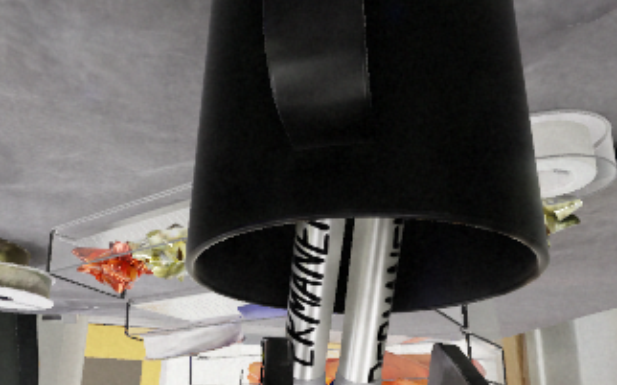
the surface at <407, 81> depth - 11.4 centimeters.
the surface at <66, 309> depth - 66.6 centimeters.
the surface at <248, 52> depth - 12.7 centimeters.
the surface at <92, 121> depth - 28.1 centimeters.
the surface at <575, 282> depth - 53.4 centimeters.
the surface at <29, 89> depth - 24.9 centimeters.
